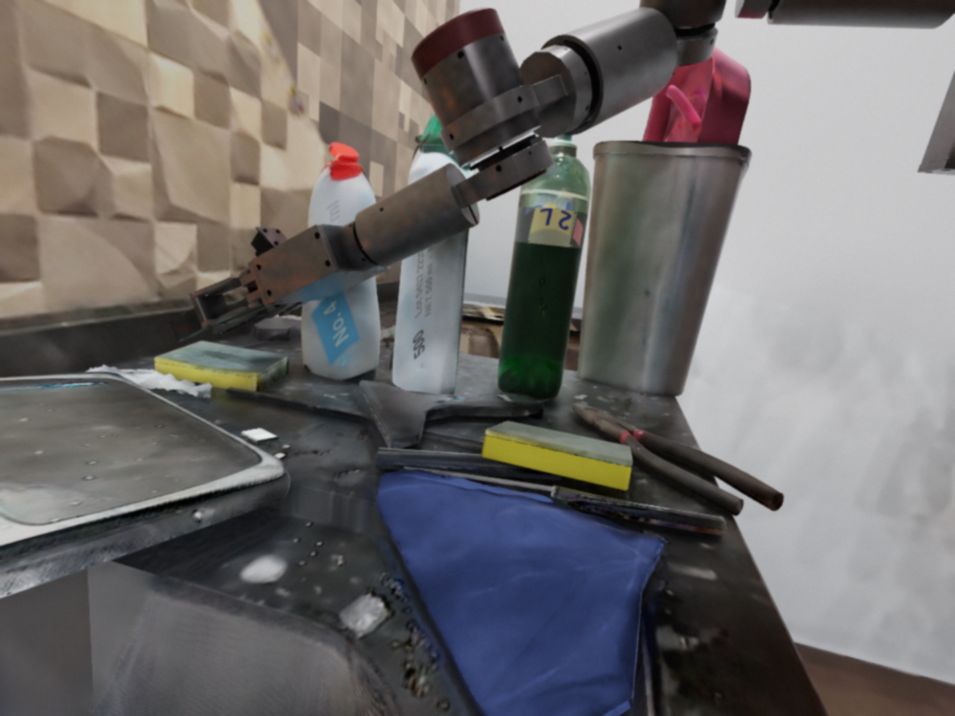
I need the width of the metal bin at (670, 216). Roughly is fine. 15 cm
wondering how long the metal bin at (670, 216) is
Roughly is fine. 29 cm
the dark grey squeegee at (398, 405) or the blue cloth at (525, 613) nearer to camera the blue cloth
